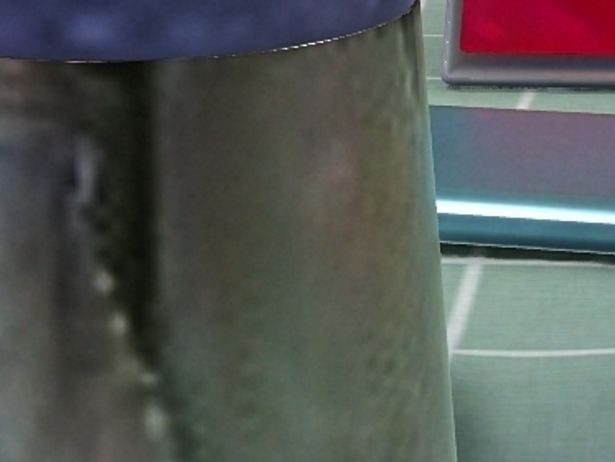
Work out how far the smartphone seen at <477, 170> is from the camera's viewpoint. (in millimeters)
around 404 millimeters
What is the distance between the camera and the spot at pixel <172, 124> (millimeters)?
around 218 millimeters
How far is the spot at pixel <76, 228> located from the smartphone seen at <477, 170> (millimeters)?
around 192 millimeters
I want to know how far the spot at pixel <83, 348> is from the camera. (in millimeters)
around 224 millimeters
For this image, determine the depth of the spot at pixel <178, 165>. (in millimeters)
around 219 millimeters
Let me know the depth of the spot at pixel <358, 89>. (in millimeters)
around 227 millimeters
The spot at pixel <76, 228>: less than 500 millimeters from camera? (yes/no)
yes
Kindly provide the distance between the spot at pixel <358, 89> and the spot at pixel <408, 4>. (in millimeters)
around 15 millimeters
